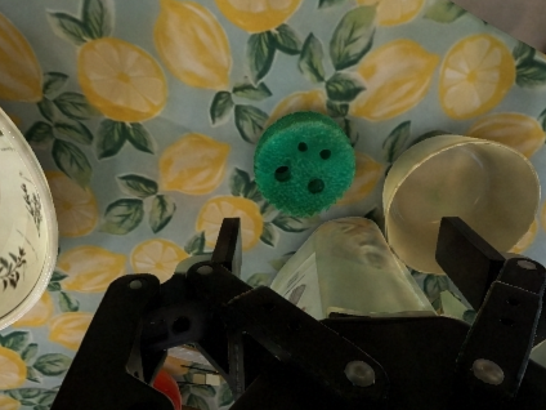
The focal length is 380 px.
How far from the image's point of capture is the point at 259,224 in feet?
1.403

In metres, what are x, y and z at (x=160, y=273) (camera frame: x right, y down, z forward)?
(-0.132, 0.080, 0.459)

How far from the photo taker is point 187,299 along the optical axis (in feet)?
0.367

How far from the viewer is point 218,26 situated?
0.328 m

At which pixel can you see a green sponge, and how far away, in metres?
[308,134], 0.338 metres

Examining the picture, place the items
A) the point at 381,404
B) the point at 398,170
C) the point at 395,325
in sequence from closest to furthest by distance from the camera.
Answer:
the point at 381,404 → the point at 395,325 → the point at 398,170

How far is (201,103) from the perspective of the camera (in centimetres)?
36.1

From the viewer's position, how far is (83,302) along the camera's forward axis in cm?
47.7

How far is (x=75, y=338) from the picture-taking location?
0.507m

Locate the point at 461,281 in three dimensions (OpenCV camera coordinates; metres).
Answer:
(0.072, 0.029, 0.143)

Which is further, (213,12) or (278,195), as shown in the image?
(278,195)

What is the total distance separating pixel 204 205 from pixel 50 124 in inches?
6.50

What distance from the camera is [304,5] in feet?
1.049

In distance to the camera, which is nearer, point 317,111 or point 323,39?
point 323,39

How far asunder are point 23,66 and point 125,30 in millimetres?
99

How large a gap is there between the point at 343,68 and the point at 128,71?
19.7cm

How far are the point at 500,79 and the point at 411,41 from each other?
9.8 centimetres

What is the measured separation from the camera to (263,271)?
460mm
